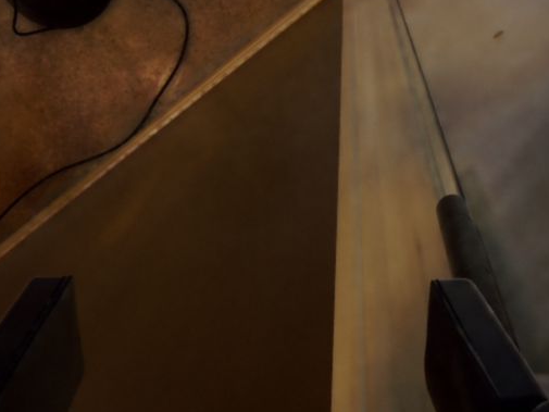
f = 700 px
Prompt: the camera and the surface at 102,282 less than 310 millimeters apart?
Response: Nope

Prompt: Which of the surface at 306,23 and the surface at 383,214 is the camera farther from?
Response: The surface at 306,23

Prompt: Report the depth value at the surface at 80,220.
Response: Approximately 1110 millimeters

